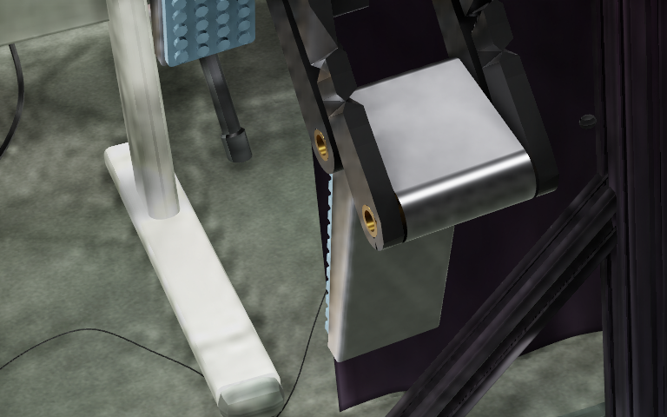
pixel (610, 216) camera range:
1.91m
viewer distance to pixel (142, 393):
2.21m
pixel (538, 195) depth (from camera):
0.39m
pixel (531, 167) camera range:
0.39m
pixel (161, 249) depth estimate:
2.35m
